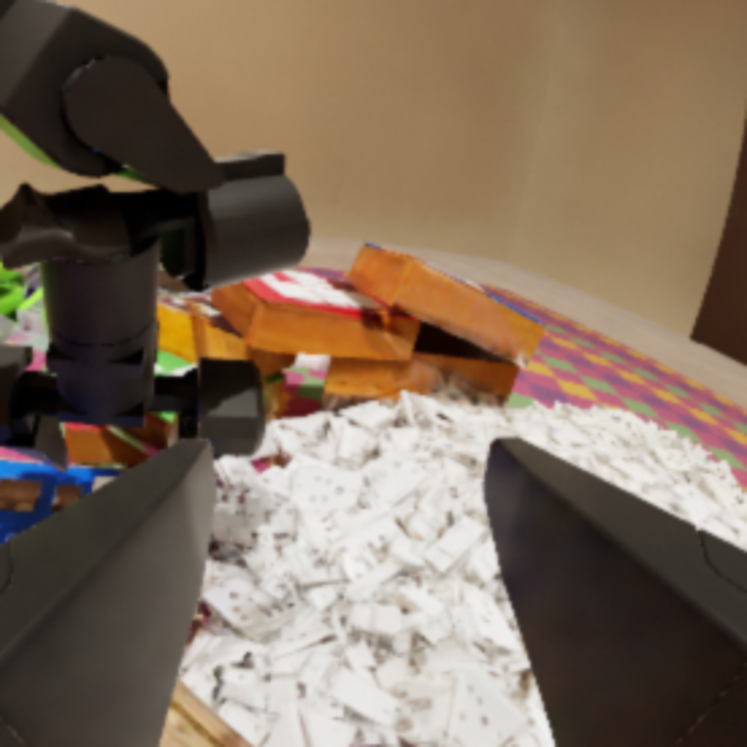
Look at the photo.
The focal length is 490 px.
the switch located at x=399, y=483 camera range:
39.4 centimetres
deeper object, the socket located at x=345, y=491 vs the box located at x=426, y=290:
the box
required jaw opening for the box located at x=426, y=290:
5.5 centimetres
